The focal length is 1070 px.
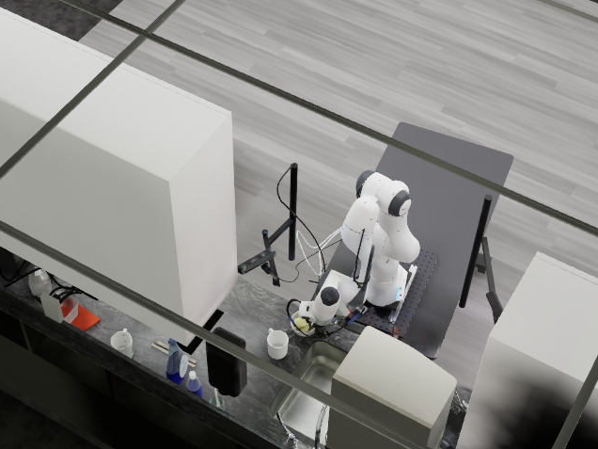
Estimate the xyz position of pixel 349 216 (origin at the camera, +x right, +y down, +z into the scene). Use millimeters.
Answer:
(180, -30, 3835)

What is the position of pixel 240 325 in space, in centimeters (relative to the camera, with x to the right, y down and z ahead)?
(-23.2, 39.8, 424.7)

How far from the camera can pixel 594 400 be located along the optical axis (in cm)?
263.4

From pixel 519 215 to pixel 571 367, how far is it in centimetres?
311.1

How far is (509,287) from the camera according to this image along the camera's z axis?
211.72 inches

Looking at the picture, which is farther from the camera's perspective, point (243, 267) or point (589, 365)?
point (243, 267)

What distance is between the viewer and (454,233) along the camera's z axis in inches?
184.18

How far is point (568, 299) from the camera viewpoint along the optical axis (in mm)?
2759

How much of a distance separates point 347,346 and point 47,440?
152.3 cm

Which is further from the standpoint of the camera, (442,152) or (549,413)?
(442,152)

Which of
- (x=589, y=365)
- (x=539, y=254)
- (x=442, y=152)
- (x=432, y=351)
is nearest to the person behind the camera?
(x=589, y=365)

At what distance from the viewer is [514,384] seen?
2769 mm

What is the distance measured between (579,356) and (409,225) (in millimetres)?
2087

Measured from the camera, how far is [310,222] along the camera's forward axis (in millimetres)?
5612

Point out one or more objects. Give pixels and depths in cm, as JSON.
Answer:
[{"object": "white mug", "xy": [277, 344], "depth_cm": 418.5}]

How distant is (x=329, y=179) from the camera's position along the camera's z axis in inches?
228.47

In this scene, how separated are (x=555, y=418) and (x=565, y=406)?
7.5 cm

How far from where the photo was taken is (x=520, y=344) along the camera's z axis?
8.757ft
